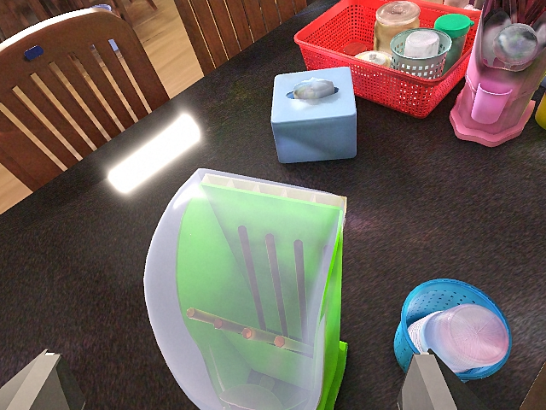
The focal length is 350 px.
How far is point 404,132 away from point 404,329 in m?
0.395

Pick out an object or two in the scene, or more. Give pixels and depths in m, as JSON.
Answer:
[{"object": "chair", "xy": [52, 44], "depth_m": 0.715}, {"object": "blue tissue box", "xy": [304, 126], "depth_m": 0.558}, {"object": "red tray", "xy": [445, 82], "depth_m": 0.594}, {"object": "green caddy", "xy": [239, 250], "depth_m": 0.186}]

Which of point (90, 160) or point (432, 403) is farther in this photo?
point (90, 160)

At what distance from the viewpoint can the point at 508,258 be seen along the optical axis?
457 mm

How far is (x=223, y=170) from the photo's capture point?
643 mm

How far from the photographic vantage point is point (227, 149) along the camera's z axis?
2.212 feet

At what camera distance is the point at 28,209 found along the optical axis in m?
0.668

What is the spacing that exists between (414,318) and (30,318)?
539 millimetres

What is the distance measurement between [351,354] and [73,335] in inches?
14.96

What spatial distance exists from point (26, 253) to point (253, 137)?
446 millimetres

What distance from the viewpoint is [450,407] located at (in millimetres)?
94

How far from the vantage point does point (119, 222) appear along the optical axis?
60.9 centimetres

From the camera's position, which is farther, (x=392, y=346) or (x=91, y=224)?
(x=91, y=224)

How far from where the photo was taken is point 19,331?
20.24 inches

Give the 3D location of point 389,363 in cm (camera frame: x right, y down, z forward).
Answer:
(13.4, 18.2, 40.7)

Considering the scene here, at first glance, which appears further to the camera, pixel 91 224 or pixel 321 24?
pixel 321 24

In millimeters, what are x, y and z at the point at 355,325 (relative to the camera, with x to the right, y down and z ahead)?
(102, 149, 439)

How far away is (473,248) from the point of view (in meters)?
0.473
